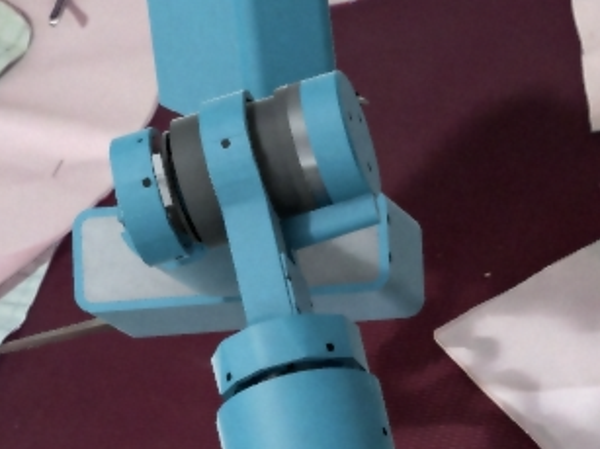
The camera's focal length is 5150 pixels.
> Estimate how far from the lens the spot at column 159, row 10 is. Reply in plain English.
Maybe 2.50 m.
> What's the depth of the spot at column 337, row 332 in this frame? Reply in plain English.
Somewhere near 2.08 m.
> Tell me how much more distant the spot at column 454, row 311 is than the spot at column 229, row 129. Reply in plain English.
Approximately 0.47 m.
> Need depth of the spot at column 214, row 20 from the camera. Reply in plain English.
That's 2.43 m.
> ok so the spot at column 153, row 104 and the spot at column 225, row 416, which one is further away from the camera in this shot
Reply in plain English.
The spot at column 153, row 104 is farther.
